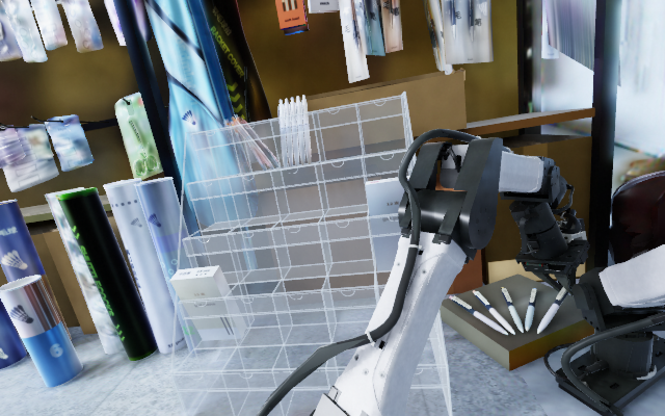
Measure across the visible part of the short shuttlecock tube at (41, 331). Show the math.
Physical span ≈ 22.8 cm
Edge pixels: (20, 288), (67, 381)
Span in pixels = √((67 − 20)² + (381 − 288)²) = 104 px
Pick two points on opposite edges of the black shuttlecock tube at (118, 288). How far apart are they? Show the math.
Physical span ≈ 38.1 cm
Edge pixels: (78, 197), (148, 356)
Span in pixels = √((148 − 78)² + (356 − 197)²) = 174 px
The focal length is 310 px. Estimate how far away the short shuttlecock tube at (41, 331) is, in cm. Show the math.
Depth = focal length × physical span ÷ span in pixels = 310 × 22.8 ÷ 104 = 68.0 cm
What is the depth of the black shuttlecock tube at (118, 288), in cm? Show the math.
Depth = focal length × physical span ÷ span in pixels = 310 × 38.1 ÷ 174 = 67.9 cm
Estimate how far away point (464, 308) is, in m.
0.614
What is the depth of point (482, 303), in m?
0.621
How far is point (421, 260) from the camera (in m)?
0.322
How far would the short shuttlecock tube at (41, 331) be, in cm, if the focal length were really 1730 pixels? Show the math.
Depth = focal length × physical span ÷ span in pixels = 1730 × 22.8 ÷ 104 = 379.3 cm
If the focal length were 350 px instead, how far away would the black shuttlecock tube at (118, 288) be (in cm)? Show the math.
Depth = focal length × physical span ÷ span in pixels = 350 × 38.1 ÷ 174 = 76.6 cm
